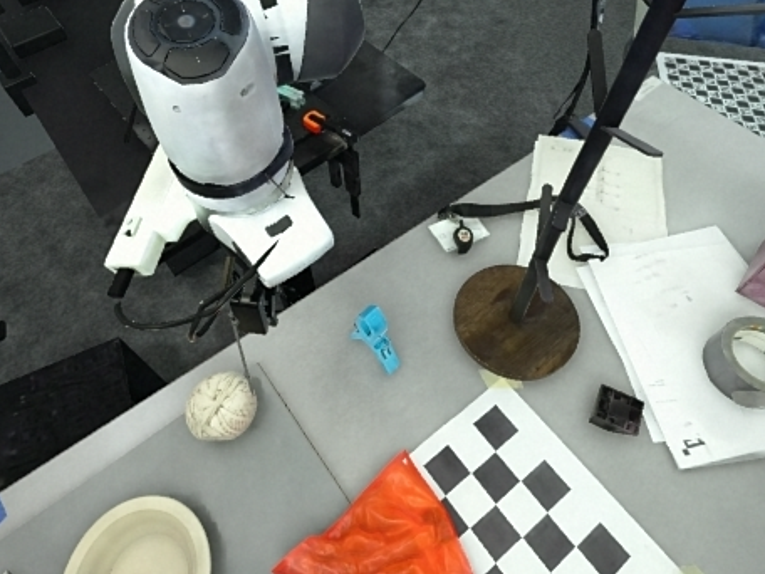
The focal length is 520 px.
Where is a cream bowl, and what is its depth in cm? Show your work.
Location: (173, 539)
Opposite edges: (65, 569), (210, 569)
Apparent size = 210 - 65 = 145 px
Physical size: about 15.7 cm
Depth = focal length * physical size / apparent size = 520 * 15.7 / 145 = 56.3 cm
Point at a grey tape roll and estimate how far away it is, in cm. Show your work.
Location: (725, 373)
Opposite edges: (744, 317), (744, 405)
Apparent size = 405 - 317 = 88 px
Physical size: about 10.7 cm
Depth = focal length * physical size / apparent size = 520 * 10.7 / 88 = 63.2 cm
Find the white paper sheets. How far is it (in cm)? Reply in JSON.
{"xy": [643, 306], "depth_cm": 72.5}
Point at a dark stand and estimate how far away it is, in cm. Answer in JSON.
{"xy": [509, 316], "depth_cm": 71.2}
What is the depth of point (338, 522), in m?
0.573
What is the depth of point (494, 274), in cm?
76.0
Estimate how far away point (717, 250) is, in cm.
77.1
